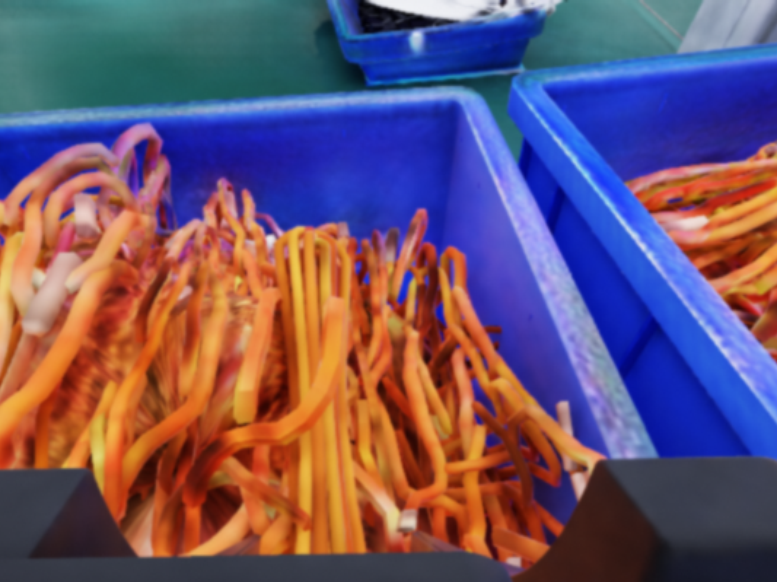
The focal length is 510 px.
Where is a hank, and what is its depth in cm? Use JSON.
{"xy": [366, 468], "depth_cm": 17.6}
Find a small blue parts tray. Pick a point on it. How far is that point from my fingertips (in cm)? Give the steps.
Where the fingertips would meet: at (337, 544), depth ~ 15.2 cm
Small blue parts tray: at (471, 51), depth ~ 59.6 cm
Forward = object depth - fingertip depth = 59.6 - 15.2 = 44.4 cm
Right of the fingertips ~ 16.6 cm
Down from the fingertips ~ -35.8 cm
Straight-line distance = sqrt(forward**2 + right**2 + down**2) = sqrt(44.4**2 + 16.6**2 + (-35.8)**2) = 59.4 cm
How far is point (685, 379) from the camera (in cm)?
21.2
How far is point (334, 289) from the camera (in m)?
0.208
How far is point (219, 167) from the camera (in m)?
0.333
